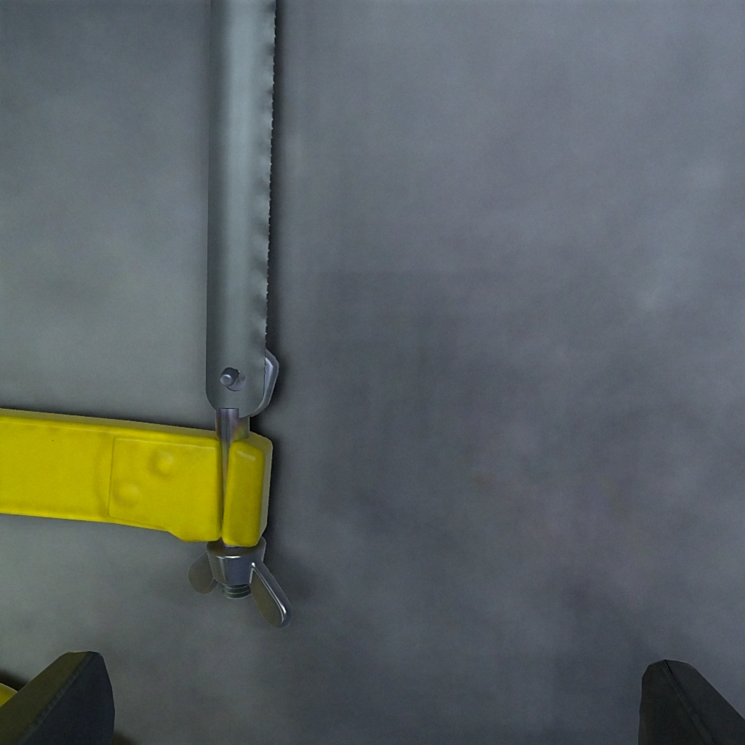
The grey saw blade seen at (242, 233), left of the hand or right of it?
The grey saw blade seen at (242, 233)? left.
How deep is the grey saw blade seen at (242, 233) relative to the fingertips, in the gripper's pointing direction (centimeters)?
5.1 cm forward.
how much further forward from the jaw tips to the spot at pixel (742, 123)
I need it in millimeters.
Approx. 69 mm.
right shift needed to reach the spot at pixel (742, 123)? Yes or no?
yes
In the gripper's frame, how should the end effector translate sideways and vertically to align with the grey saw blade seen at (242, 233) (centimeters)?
It's 2.3 cm to the left and 4.6 cm up.
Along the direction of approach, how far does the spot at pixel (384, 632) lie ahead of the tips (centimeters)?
Close to 3.9 cm.
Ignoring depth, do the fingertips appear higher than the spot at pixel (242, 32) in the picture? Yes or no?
No.
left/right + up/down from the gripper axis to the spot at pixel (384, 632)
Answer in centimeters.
Aligning the claw with the spot at pixel (384, 632) in the gripper's own frame takes 0.1 cm to the right and 3.5 cm down.
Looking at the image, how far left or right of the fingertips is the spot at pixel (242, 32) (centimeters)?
From here, 2.2 cm to the left.
